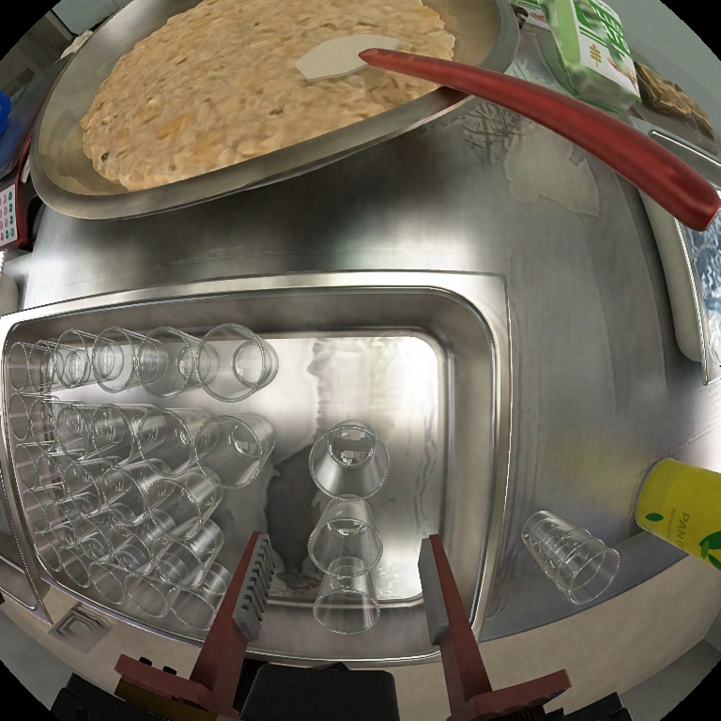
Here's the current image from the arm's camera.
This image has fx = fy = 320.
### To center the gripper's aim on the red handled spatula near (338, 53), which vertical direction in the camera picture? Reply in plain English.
Go up.

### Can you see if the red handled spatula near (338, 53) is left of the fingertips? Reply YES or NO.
YES.

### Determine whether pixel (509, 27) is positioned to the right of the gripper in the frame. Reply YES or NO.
YES.

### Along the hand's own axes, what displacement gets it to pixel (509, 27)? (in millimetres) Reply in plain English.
The hand-frame displacement from the fingertips to pixel (509, 27) is 117 millimeters to the right, 309 millimeters up and 106 millimeters forward.

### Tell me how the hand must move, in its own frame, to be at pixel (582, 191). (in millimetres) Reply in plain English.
254 millimeters to the right, 213 millimeters up and 220 millimeters forward, relative to the hand.

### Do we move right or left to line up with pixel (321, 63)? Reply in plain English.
I'd say left.

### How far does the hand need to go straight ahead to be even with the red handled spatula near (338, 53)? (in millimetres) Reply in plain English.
Looks like 138 millimeters.

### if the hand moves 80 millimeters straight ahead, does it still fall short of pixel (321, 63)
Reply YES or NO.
YES.

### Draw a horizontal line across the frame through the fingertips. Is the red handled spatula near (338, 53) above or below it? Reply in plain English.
The red handled spatula near (338, 53) appears above the fingertips in the frame.

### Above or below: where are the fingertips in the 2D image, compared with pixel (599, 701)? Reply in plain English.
In the 2D image, the fingertips are above pixel (599, 701).

